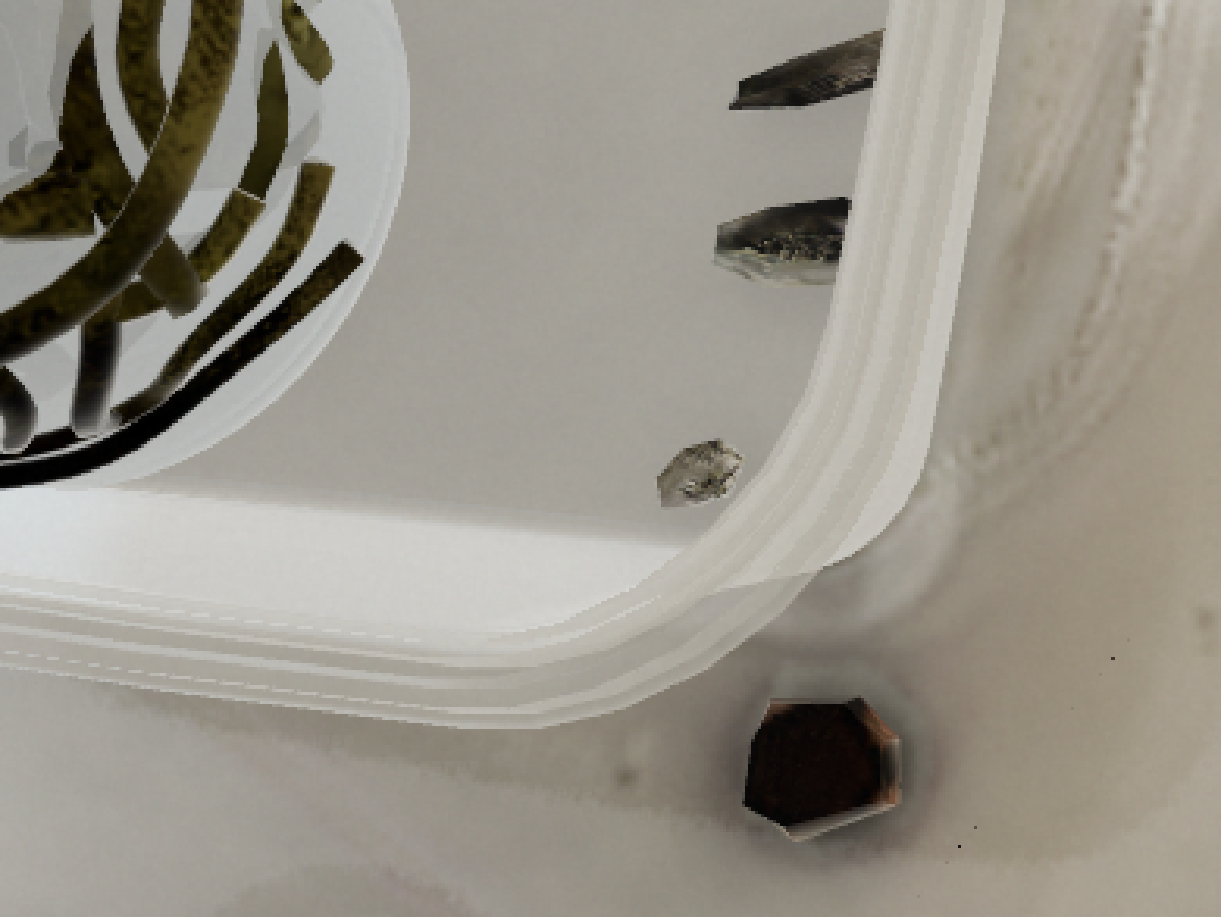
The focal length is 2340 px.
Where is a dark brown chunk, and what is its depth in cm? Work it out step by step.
Pixel: (815, 746)
Edge pixels: (749, 768), (898, 768)
Size in pixels = 898 - 749 = 149 px
Real size ≈ 1.5 cm
Distance from the camera = focal length · real size / size in pixels = 2340 · 1.5 / 149 = 23.6 cm
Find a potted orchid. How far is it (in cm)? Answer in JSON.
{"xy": [214, 51], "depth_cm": 20.2}
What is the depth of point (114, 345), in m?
0.22
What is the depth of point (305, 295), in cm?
23.7
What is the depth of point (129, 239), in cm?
20.4
